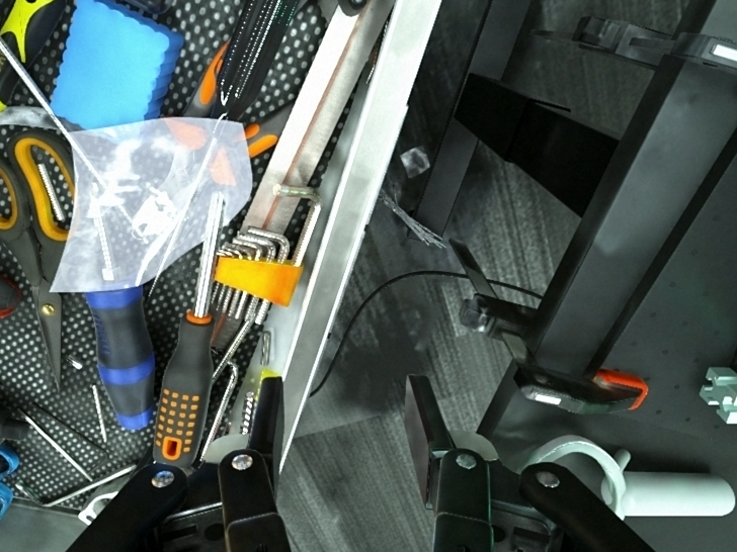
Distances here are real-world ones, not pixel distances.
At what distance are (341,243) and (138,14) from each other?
0.158 m

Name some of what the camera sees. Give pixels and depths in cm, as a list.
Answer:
- clear plastic bag (149, 198): 27.6 cm
- blue block (101, 76): 24.2 cm

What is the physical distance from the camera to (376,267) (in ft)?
3.895

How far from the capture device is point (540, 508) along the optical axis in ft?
0.417

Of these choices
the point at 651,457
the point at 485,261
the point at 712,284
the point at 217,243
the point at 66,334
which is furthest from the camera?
the point at 485,261

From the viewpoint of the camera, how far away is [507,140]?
712mm

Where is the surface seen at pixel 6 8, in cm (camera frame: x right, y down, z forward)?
(-19.0, -14.1, 24.9)

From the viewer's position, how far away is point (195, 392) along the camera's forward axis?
316 millimetres

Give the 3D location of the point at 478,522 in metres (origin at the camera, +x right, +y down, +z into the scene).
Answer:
(0.022, 0.051, 0.114)

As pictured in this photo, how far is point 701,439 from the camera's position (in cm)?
46.4

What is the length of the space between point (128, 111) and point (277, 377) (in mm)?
171

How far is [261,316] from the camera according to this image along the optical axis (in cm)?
32.6

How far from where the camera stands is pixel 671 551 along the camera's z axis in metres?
0.529

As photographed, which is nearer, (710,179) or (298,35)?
(298,35)

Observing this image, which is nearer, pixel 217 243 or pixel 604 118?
pixel 217 243

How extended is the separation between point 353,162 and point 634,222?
0.731 ft

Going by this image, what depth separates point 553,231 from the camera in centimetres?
117.7

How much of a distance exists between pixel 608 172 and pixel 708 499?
0.920ft
